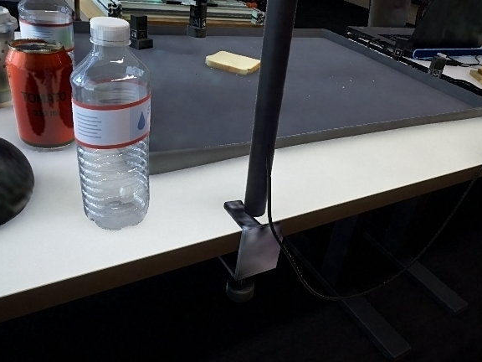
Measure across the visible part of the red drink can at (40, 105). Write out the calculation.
Actual size: about 13.0 cm
Endpoints: (38, 38), (42, 148)
Apparent size = sqrt((42 - 38)^2 + (148 - 38)^2) = 110 px
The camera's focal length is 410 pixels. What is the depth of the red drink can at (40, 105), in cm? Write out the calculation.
Distance from the camera = focal length * actual size / apparent size = 410 * 13.0 / 110 = 48.5 cm
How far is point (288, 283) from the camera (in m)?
1.407
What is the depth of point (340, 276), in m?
1.363
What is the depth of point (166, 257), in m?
0.405
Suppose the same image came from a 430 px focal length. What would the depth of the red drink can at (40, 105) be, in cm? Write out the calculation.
Distance from the camera = focal length * actual size / apparent size = 430 * 13.0 / 110 = 50.8 cm
